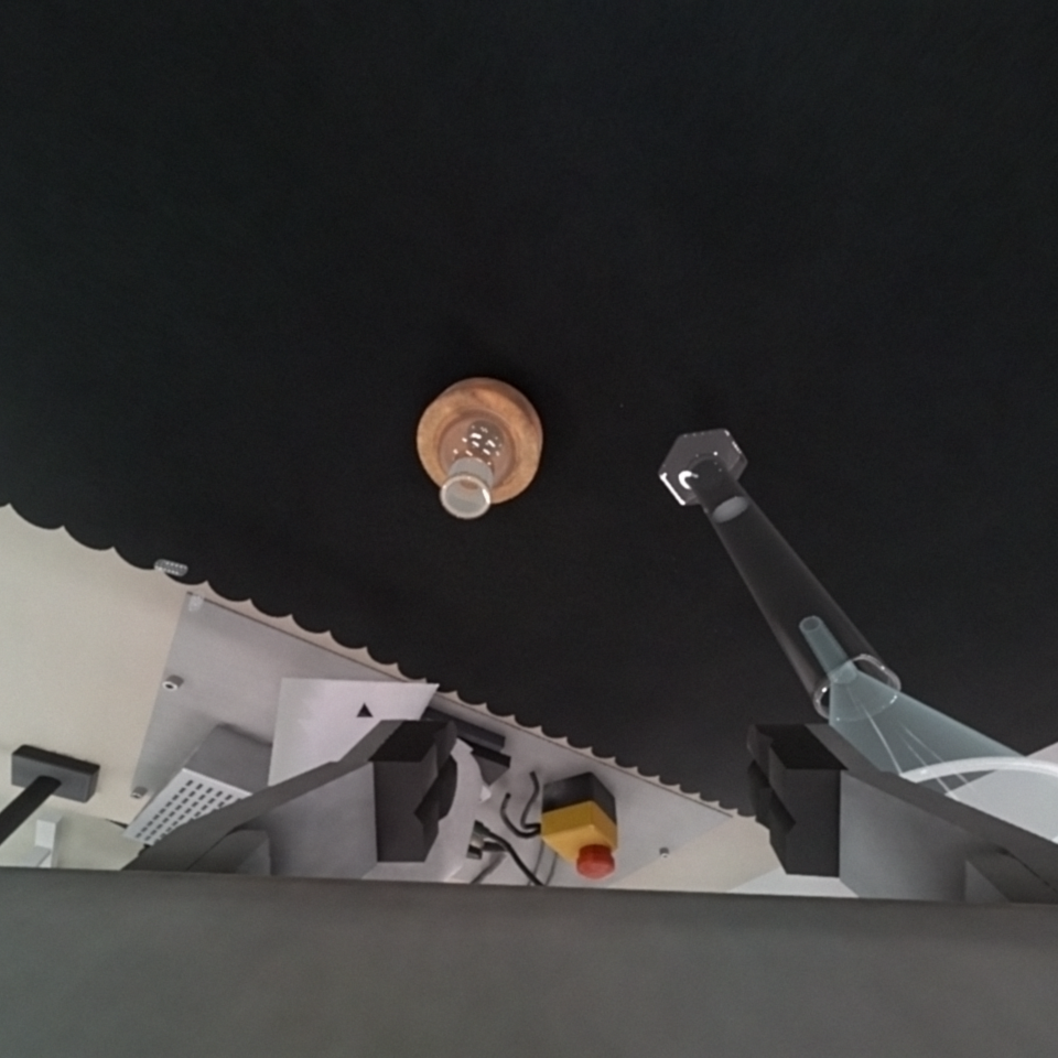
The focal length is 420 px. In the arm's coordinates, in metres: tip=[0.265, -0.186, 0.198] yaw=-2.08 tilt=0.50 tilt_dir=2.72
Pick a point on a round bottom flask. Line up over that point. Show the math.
Round bottom flask: at (471, 459)
Where the gripper would land: (580, 420)
Offset right in the picture ≈ -0.061 m
Offset up in the picture ≈ 0.003 m
Picture right, in the arm's axes = (cos(yaw), sin(yaw)) = (cos(-2.08), sin(-2.08)) = (-0.487, -0.873)
Picture up, in the arm's axes = (-sin(yaw), cos(yaw)) = (0.873, -0.487)
Move = offset right × picture right + offset up × picture up = -0.061 × (-0.487, -0.873) + 0.003 × (0.873, -0.487) = (0.032, 0.052) m
Target = tip + move = (0.265, -0.186) + (0.032, 0.052) = (0.297, -0.134) m
Distance to move = √(0.032² + 0.052²) = 0.061 m
Lined up before the move (within 0.02 m)? 0.061 ≥ 0.02, so no
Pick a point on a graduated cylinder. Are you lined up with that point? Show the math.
Graduated cylinder: at (756, 554)
Where the gripper would land: (580, 420)
Offset right in the picture ≈ 0.079 m
Offset up in the picture ≈ -0.029 m
Picture right, in the arm's axes = (cos(yaw), sin(yaw)) = (cos(-2.08), sin(-2.08)) = (-0.487, -0.873)
Picture up, in the arm's axes = (-sin(yaw), cos(yaw)) = (0.873, -0.487)
Move = offset right × picture right + offset up × picture up = 0.079 × (-0.487, -0.873) + (-0.029) × (0.873, -0.487) = (-0.064, -0.055) m
Target = tip + move = (0.265, -0.186) + (-0.064, -0.055) = (0.201, -0.241) m
Distance to move = √((-0.064)² + (-0.055)²) = 0.084 m
Lined up (within 0.02 m)? 0.084 ≥ 0.02, so no
